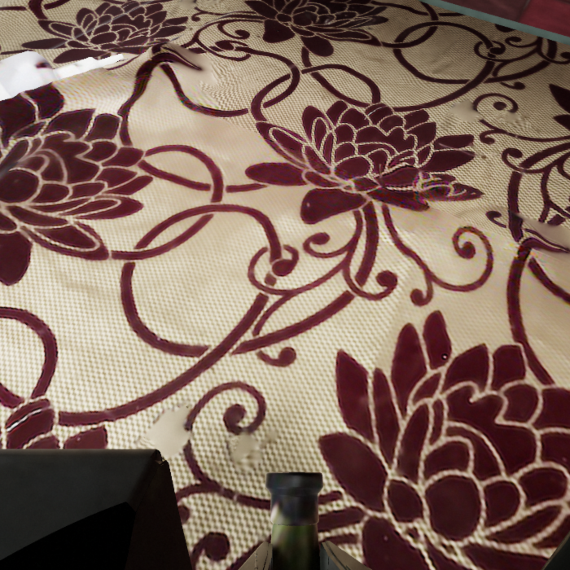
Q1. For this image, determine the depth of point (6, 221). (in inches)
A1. 9.9

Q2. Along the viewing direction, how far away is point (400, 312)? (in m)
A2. 0.217

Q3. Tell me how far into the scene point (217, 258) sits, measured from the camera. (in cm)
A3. 24.3

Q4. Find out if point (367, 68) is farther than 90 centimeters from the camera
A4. nope

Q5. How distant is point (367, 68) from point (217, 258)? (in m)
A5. 0.256

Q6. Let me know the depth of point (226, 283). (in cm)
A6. 23.6

